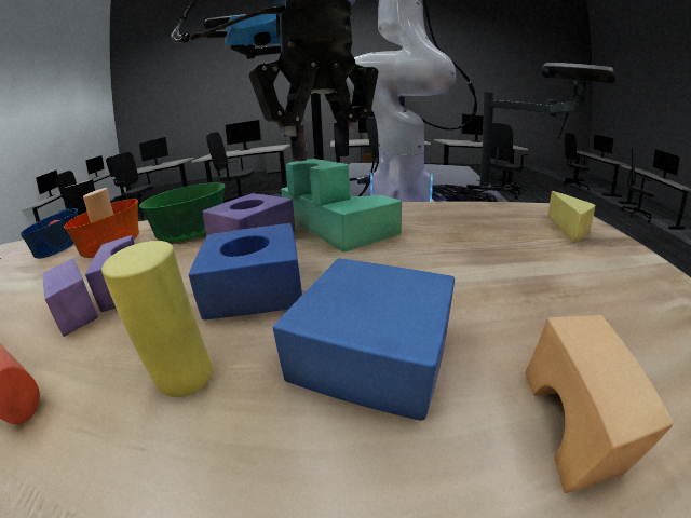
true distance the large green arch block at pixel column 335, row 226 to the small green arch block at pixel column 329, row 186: 4.3 cm
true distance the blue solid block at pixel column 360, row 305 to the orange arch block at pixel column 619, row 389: 12.4 cm
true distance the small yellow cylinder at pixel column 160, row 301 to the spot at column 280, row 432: 7.9 cm
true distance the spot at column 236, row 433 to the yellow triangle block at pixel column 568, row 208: 40.5 cm
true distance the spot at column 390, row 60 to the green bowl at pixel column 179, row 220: 53.7 cm
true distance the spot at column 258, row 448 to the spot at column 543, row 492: 12.4 cm
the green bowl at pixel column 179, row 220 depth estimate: 32.2 cm
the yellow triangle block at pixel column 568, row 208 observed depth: 30.8 cm
